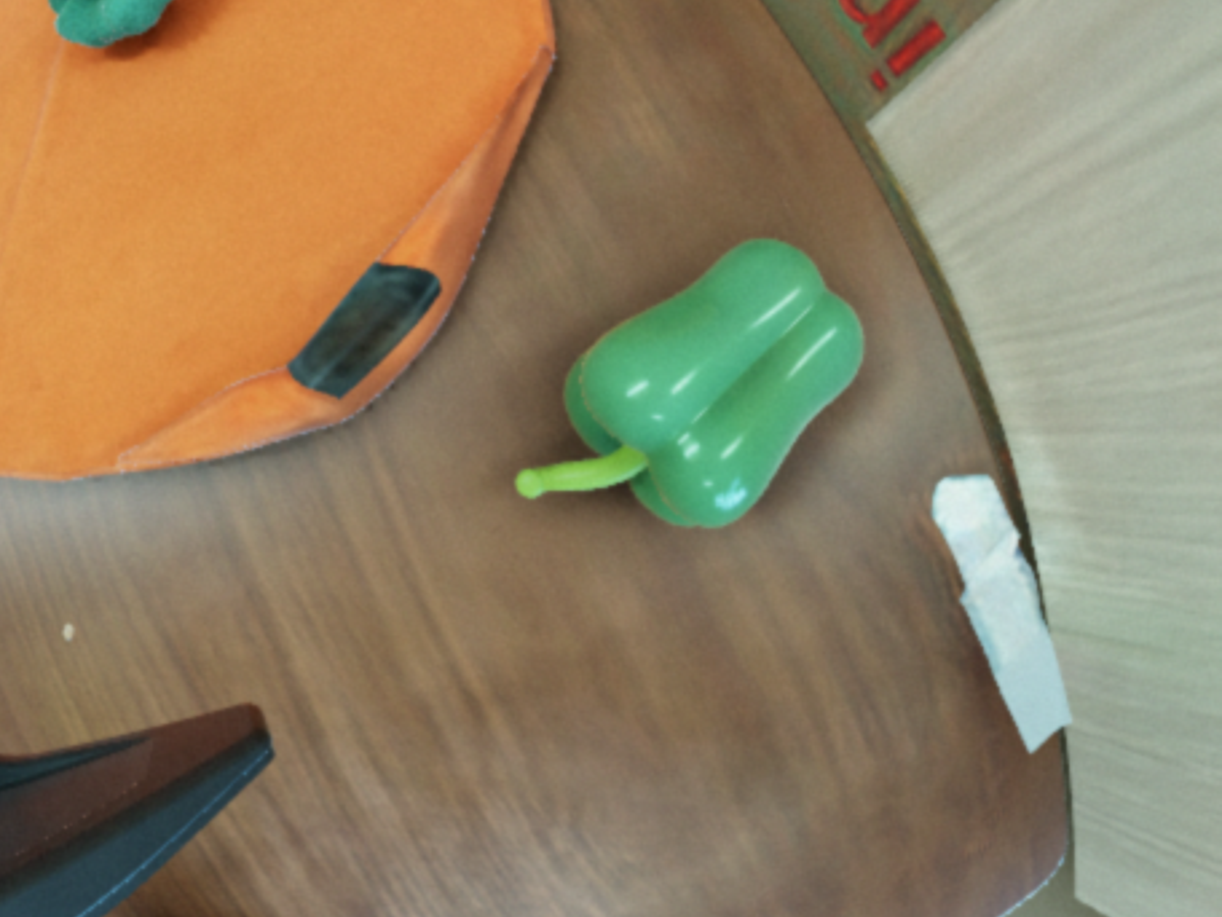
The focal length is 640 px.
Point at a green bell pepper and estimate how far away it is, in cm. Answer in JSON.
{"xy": [698, 360], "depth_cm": 10.7}
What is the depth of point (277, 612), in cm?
14.5
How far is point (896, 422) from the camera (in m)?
0.149
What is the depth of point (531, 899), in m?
0.136
